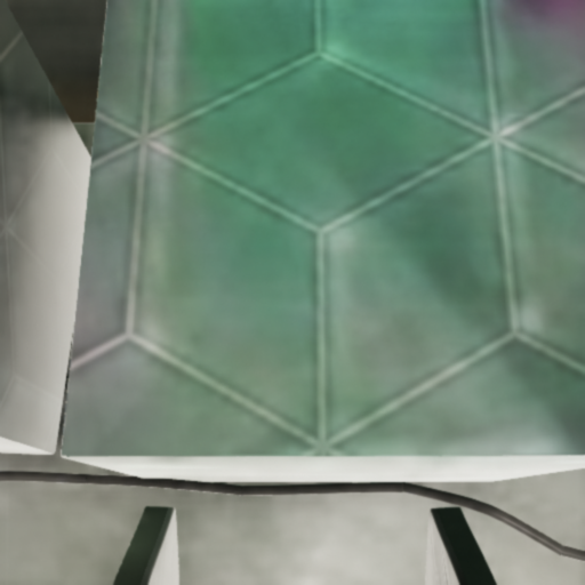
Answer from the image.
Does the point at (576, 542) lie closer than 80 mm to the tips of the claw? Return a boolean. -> False
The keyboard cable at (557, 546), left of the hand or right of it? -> Right
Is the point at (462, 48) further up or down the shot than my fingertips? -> Up
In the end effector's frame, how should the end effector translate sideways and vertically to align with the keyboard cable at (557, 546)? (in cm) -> Right 6.7 cm, down 1.3 cm
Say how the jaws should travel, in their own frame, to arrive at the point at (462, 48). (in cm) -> Right 3.6 cm, up 11.1 cm, forward 1.5 cm
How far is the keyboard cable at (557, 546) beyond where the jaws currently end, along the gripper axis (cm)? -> 1.6 cm
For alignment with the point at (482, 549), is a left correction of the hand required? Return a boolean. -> False
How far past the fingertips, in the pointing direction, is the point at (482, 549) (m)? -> 0.056 m
